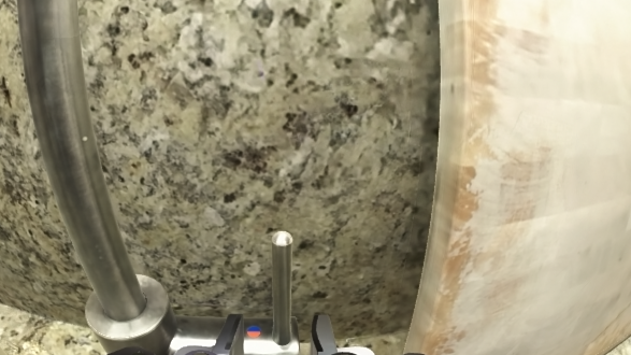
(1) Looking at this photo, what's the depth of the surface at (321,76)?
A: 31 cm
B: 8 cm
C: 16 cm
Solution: C
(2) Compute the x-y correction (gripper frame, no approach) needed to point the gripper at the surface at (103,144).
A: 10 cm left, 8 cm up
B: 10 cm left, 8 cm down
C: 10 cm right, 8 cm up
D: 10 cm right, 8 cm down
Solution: A
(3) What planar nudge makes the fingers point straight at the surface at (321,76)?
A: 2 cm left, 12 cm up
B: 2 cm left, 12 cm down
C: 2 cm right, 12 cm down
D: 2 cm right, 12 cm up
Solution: D
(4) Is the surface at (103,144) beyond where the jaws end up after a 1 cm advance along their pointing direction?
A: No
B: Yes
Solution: B
